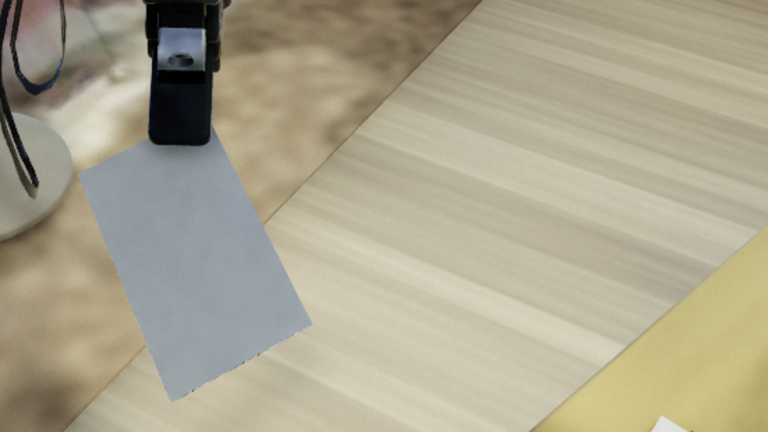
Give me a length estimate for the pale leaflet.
3.3 in
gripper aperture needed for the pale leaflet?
2.0 in
